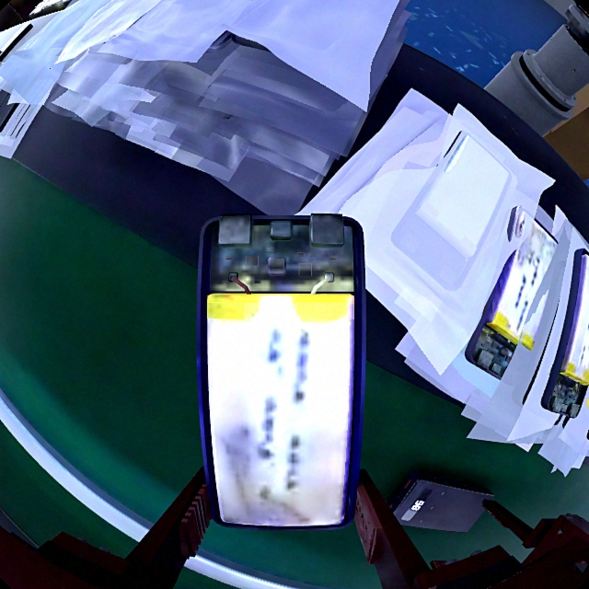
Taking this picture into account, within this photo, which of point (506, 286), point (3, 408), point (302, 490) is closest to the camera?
point (302, 490)

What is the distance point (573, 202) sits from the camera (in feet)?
0.82

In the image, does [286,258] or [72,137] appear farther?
[72,137]

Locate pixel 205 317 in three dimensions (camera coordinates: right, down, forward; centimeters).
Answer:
(-3.6, 1.0, 11.1)

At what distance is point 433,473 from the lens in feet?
0.79

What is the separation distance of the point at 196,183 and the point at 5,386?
0.40 meters

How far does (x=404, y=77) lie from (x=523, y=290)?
0.908 feet

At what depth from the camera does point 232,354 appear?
99mm

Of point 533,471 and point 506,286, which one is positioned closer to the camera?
point 506,286

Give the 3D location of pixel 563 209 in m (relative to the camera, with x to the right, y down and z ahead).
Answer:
(0.371, -0.117, 0.249)

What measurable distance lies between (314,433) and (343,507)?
4.0 centimetres

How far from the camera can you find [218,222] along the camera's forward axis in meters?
0.11

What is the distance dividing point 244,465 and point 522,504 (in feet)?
1.52

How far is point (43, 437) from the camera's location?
235 millimetres

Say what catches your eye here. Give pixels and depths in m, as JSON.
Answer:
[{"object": "white sheet", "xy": [419, 260], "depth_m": 0.178}, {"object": "open power bank", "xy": [291, 353], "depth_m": 0.100}]

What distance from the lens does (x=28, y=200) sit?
24.9cm

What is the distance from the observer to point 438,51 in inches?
40.59

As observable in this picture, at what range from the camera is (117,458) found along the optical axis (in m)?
0.24
